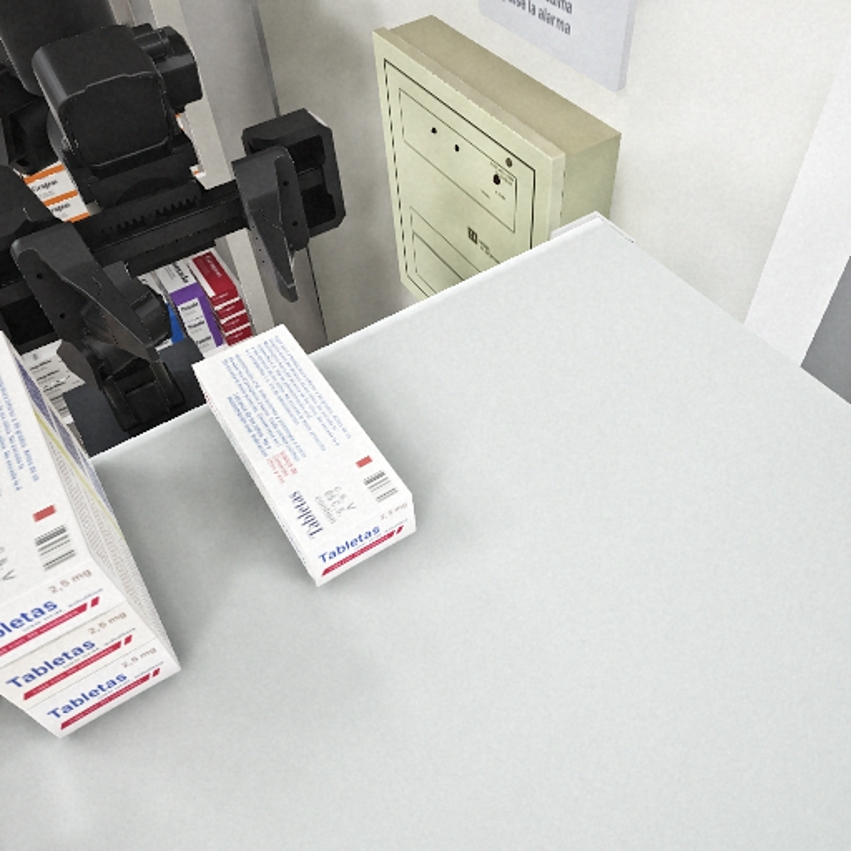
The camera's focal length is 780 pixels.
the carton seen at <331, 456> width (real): 46 millimetres
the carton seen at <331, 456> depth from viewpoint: 290 millimetres
